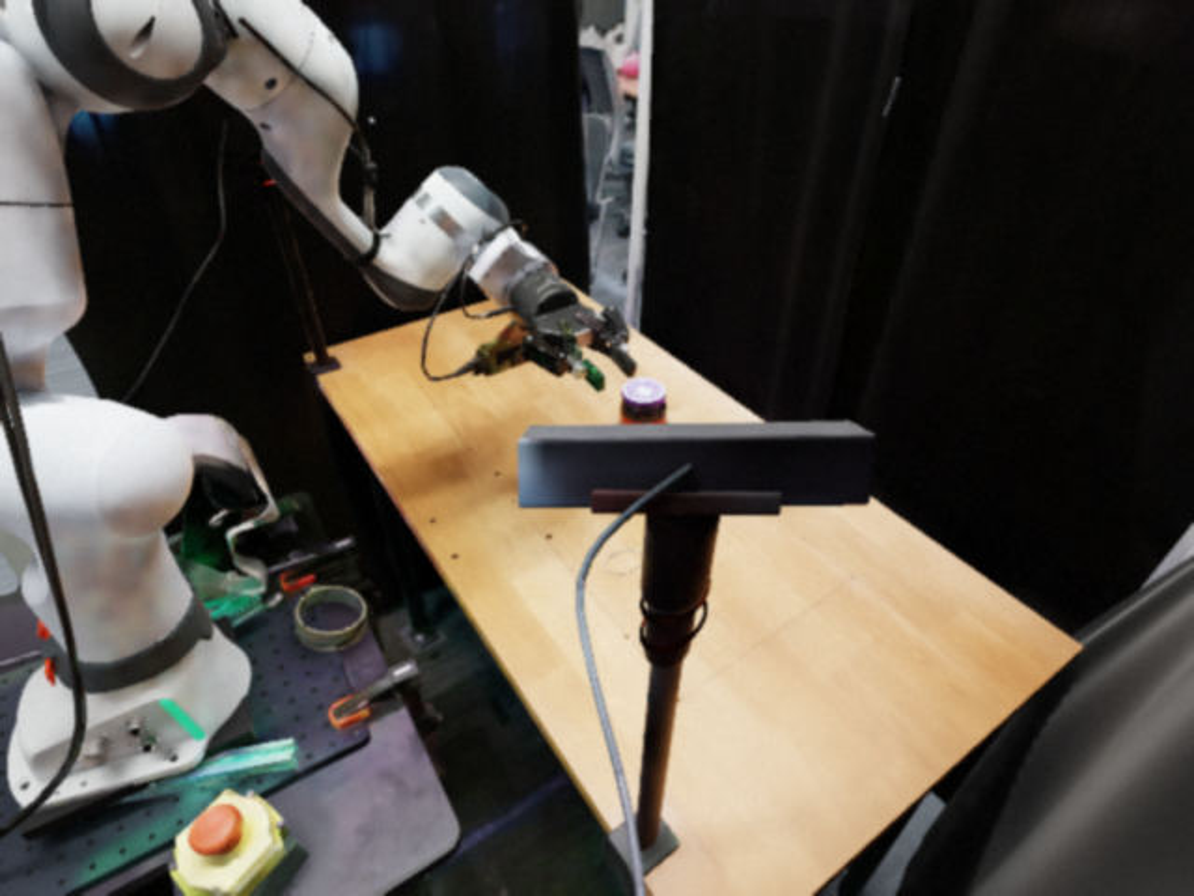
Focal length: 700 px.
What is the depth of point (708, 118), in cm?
137.9
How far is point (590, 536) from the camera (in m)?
0.983
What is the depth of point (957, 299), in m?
1.111
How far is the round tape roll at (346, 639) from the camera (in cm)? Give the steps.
Physical size ≈ 8.8 cm
Edge pixels: (294, 617), (367, 617)
Size in pixels = 367 - 294 = 73 px
Depth = focal length * physical size / size in pixels = 700 * 8.8 / 73 = 84.4 cm
